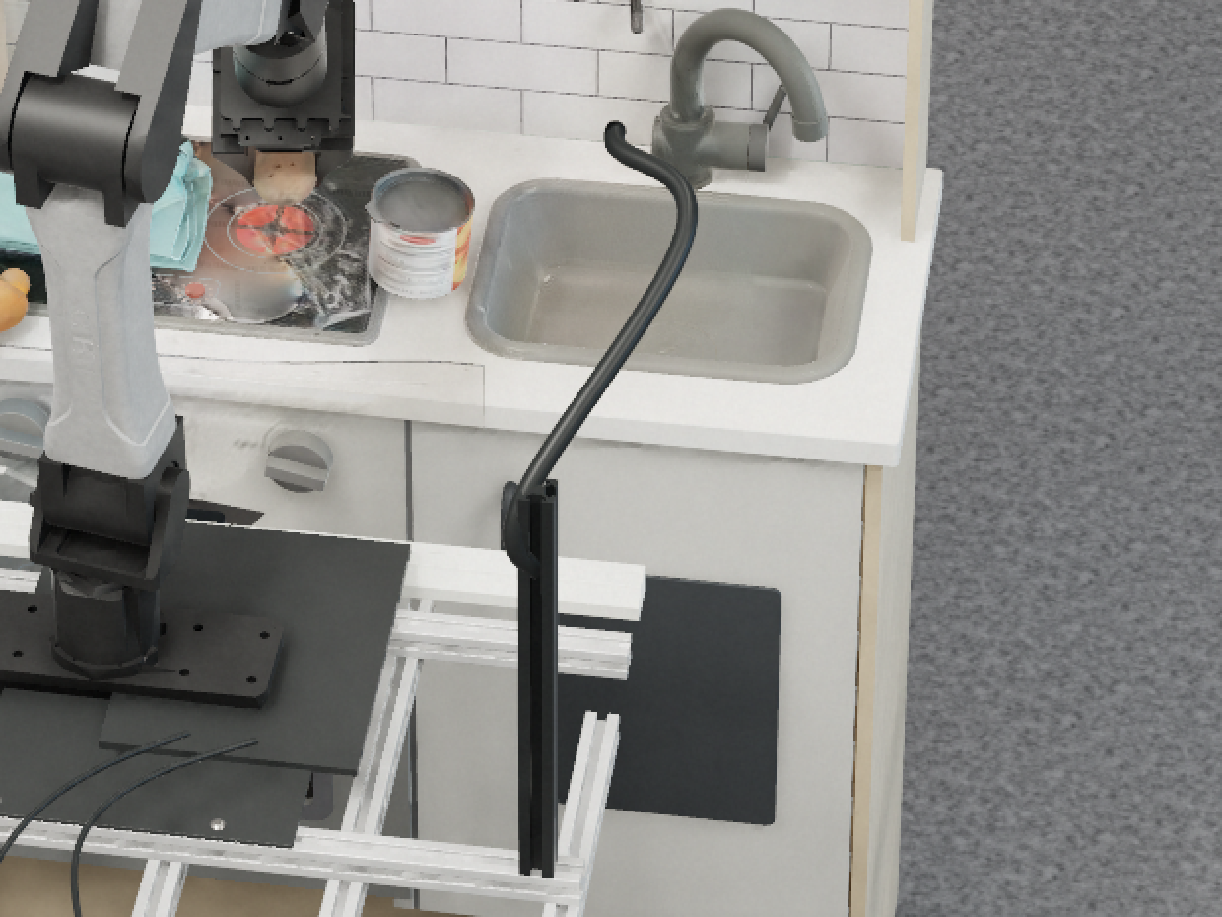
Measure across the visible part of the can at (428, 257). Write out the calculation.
Actual size ≈ 6.2 cm
Endpoints: (368, 260), (467, 256)
Size in pixels = √((467 - 368)² + (260 - 256)²) = 99 px
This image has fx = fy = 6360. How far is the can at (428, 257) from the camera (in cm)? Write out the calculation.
Depth = focal length × actual size / size in pixels = 6360 × 6.2 / 99 = 398.3 cm
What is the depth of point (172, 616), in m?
3.757
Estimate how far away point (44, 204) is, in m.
3.545
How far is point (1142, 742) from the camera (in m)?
4.587
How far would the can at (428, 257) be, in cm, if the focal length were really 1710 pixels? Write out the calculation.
Depth = focal length × actual size / size in pixels = 1710 × 6.2 / 99 = 107.1 cm
